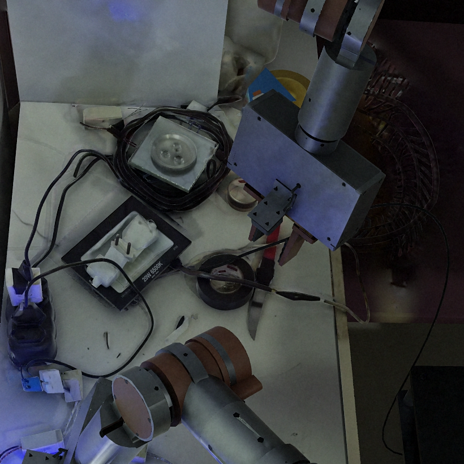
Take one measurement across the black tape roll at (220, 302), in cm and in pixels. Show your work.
Physical size ~ 6.0 cm
Edge pixels: (197, 291), (248, 300)
Apparent size = sqrt((248 - 197)**2 + (300 - 291)**2) = 52 px
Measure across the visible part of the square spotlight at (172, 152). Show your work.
Physical size ~ 8.6 cm
Edge pixels: (146, 134), (201, 172)
Apparent size = sqrt((201 - 146)**2 + (172 - 134)**2) = 67 px
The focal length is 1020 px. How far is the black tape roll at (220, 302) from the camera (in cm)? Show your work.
Depth = focal length * physical size / apparent size = 1020 * 6.0 / 52 = 117.7 cm
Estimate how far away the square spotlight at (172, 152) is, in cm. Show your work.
Depth = focal length * physical size / apparent size = 1020 * 8.6 / 67 = 130.9 cm
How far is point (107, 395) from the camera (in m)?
0.919
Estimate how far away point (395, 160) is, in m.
1.668
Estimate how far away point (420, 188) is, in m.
1.590
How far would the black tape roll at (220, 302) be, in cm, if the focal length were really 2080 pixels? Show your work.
Depth = focal length * physical size / apparent size = 2080 * 6.0 / 52 = 240.0 cm
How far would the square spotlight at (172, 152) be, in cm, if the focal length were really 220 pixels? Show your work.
Depth = focal length * physical size / apparent size = 220 * 8.6 / 67 = 28.2 cm
